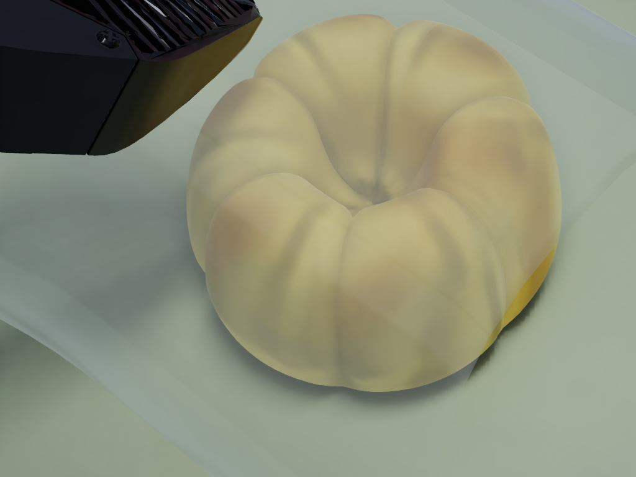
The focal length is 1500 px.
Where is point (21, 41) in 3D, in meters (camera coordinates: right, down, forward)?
(-0.053, -0.035, 0.270)

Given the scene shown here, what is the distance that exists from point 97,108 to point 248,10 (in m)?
0.051

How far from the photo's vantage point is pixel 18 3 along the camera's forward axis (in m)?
0.277

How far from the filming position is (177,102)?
313mm

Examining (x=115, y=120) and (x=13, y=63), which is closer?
(x=13, y=63)

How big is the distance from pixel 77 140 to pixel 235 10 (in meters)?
0.049

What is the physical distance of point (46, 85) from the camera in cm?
27.8

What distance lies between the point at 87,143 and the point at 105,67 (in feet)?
0.069

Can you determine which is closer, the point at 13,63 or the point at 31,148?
the point at 13,63

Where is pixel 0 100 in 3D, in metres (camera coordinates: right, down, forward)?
(-0.059, -0.025, 0.276)

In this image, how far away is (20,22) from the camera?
0.273m

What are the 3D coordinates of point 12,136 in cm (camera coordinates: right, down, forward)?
(-5.8, -1.9, 28.5)

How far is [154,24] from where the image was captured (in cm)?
29.4

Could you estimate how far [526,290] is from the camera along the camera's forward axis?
355 millimetres

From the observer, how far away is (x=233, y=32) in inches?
12.35

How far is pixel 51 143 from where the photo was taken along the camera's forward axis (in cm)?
29.1

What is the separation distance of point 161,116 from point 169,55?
0.074 feet

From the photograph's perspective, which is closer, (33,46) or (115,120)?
(33,46)

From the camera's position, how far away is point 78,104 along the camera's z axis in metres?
0.286
